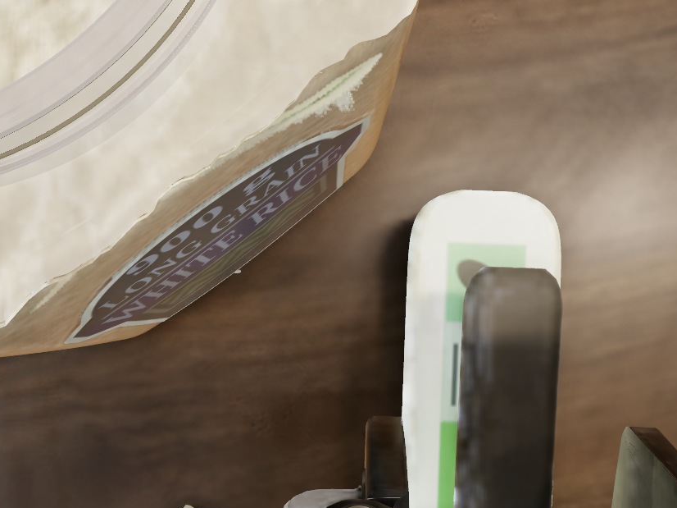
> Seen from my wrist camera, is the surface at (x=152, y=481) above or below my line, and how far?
Go 1.2 inches down.
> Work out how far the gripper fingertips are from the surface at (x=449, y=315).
1.9 inches in a straight line.
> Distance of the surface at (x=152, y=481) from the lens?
The surface at (x=152, y=481) sits about 9.1 inches away.
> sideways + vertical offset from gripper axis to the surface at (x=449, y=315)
Shift 0.3 inches left and 0.7 inches up.
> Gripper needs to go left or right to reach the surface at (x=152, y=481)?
Left, no doubt.
